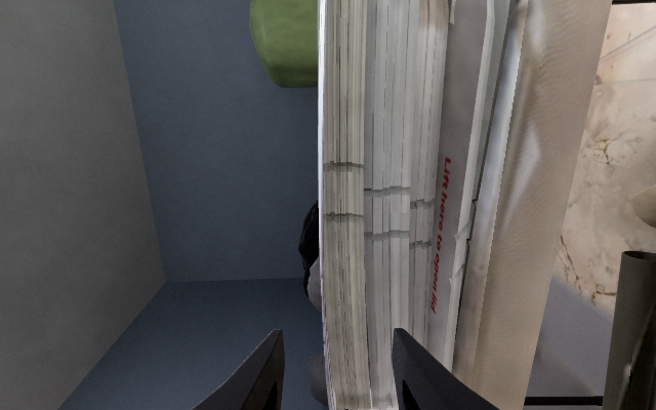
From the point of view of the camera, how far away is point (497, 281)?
212mm

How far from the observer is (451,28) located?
20.0cm

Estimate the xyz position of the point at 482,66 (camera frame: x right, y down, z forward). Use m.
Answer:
(0.081, -0.073, 0.169)

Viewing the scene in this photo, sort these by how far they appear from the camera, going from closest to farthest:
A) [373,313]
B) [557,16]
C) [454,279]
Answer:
[557,16] < [454,279] < [373,313]

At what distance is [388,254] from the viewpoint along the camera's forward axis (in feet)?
0.770

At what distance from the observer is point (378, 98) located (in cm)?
20.7

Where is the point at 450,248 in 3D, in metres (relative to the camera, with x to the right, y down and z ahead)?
(0.081, 0.029, 0.211)

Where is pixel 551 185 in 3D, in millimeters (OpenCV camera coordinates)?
(134, -12, 192)

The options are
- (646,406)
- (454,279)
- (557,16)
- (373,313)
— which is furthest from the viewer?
(646,406)

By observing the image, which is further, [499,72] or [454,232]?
[454,232]

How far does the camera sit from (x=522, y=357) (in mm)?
231

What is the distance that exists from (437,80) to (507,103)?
49 mm

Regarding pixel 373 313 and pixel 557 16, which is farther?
pixel 373 313

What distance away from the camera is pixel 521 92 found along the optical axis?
0.177 m

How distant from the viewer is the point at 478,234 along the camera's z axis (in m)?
0.215

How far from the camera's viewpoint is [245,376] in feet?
0.238

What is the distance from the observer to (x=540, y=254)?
8.10 inches

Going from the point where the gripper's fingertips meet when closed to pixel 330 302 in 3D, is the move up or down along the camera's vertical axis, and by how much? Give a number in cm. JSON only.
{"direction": "down", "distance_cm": 2.0}

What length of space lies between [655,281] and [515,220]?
87.3 centimetres

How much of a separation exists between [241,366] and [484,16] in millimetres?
185

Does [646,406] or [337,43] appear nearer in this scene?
[337,43]

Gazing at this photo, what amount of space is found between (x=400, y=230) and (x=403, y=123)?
0.243 ft

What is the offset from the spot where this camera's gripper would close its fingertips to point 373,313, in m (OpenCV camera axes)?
(0.031, 0.037, 0.139)

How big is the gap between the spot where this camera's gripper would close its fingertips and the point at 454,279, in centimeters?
14.1

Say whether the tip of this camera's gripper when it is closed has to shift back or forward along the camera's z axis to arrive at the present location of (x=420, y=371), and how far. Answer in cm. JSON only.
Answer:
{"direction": "back", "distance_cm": 3.1}

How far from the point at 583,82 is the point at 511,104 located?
37 mm
